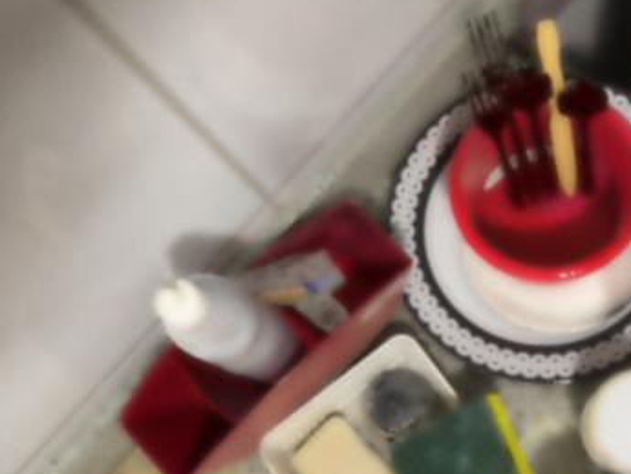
Prompt: Tell me the distance from the camera to the point at (434, 370). [m]
Response: 0.753 meters.

Prompt: What distance separates the point at (564, 172) from the camera (m)?
Response: 0.758 meters.

Prompt: I'm trying to figure out if the point at (6, 182) or the point at (628, 176) is closer to the camera. Which?
Response: The point at (6, 182).

Prompt: does the point at (602, 379) sit further than 1.5 meters away from the lens
Response: No.

Prompt: Distance of the point at (291, 105) from the lens (m)?
Response: 0.643 meters.

